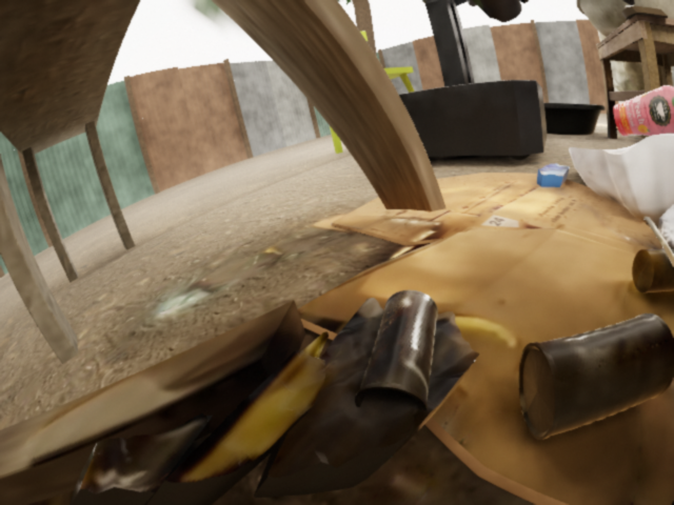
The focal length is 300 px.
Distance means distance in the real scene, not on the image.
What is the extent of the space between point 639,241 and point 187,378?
540 millimetres

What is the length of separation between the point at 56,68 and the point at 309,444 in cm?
68.2

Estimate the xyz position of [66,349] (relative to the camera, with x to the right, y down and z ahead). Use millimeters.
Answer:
(-409, 148, 306)

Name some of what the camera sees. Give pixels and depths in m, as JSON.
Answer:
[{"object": "dark tin can", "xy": [575, 392], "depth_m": 0.102}, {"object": "dark curved half-cylinder", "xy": [396, 350], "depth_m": 0.173}]

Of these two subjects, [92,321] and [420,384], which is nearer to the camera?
[420,384]

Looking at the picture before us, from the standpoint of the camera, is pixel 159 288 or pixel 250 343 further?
pixel 159 288

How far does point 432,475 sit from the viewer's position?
0.14 m

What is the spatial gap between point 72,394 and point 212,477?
0.29 metres

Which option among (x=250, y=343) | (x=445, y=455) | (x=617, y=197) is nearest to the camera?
(x=445, y=455)

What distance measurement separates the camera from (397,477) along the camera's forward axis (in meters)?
0.14

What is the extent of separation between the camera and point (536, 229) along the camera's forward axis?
1.159 feet

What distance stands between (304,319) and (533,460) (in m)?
0.23

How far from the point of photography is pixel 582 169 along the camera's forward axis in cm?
43.7

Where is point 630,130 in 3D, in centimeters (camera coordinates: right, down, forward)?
(54.3, -22.5, 33.0)

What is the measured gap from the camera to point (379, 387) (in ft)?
0.50

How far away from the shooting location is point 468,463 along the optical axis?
0.13 m

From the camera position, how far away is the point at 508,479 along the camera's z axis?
0.11 m

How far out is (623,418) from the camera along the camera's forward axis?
108 mm
